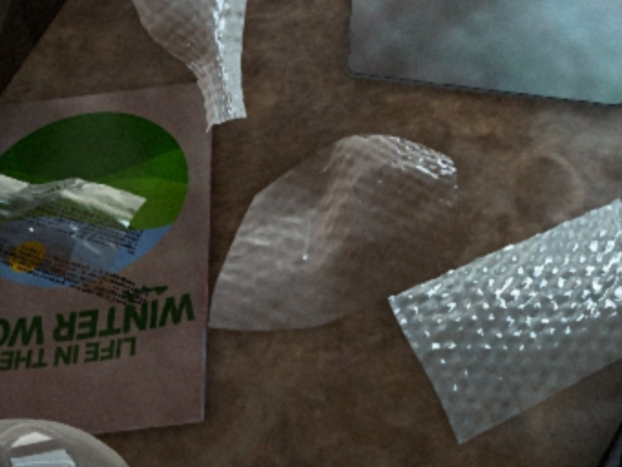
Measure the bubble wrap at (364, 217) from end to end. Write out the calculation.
True size ≈ 13.4 cm
Edges: (217, 280), (457, 179)
Size in the image = √((457 − 217)² + (280 − 179)²) = 260 px
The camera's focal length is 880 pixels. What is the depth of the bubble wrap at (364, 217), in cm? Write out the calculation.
Depth = focal length × true size ÷ size in the image = 880 × 13.4 ÷ 260 = 45.4 cm
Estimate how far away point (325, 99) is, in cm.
54.2
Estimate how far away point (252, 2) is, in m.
0.604
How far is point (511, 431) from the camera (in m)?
0.403
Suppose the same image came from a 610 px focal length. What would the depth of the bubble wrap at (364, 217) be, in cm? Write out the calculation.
Depth = focal length × true size ÷ size in the image = 610 × 13.4 ÷ 260 = 31.4 cm
